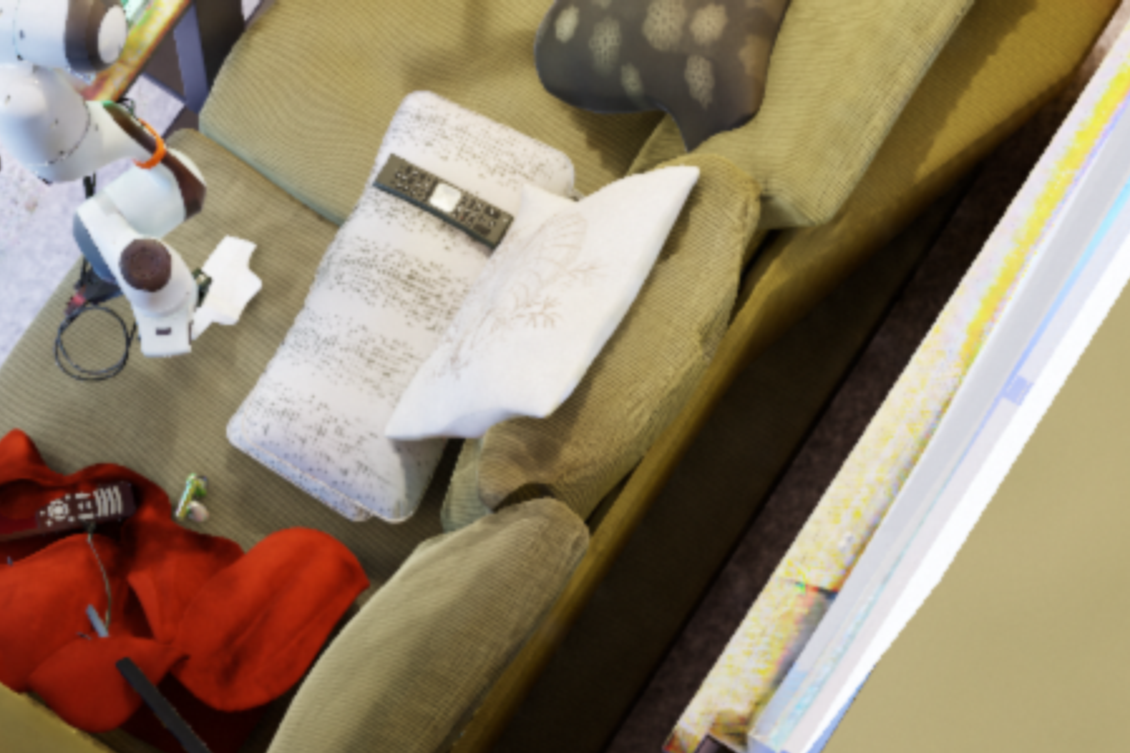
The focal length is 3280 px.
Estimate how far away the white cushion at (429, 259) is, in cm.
461.8
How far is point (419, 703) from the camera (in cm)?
401.9
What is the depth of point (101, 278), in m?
4.29
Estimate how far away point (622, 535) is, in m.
4.39
